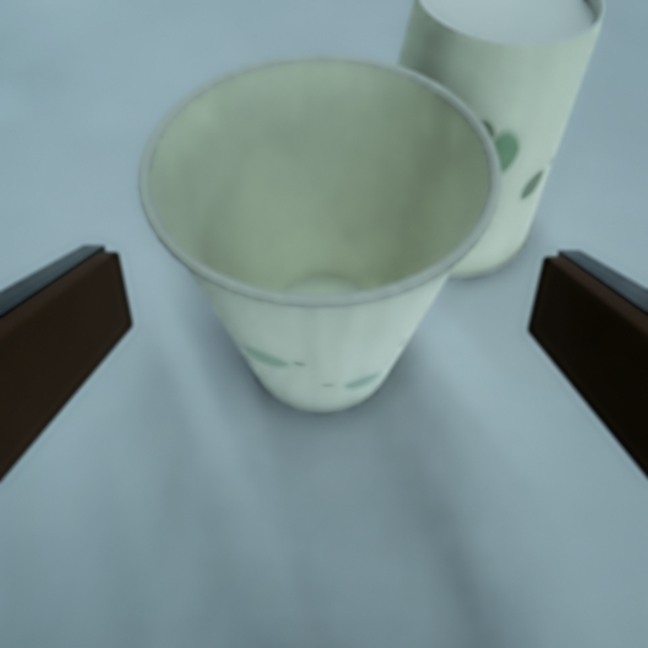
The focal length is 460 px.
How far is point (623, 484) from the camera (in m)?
0.142
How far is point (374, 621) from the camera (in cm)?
12.4
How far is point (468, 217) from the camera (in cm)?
10.3
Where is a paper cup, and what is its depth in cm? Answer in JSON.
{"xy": [336, 202], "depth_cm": 14.8}
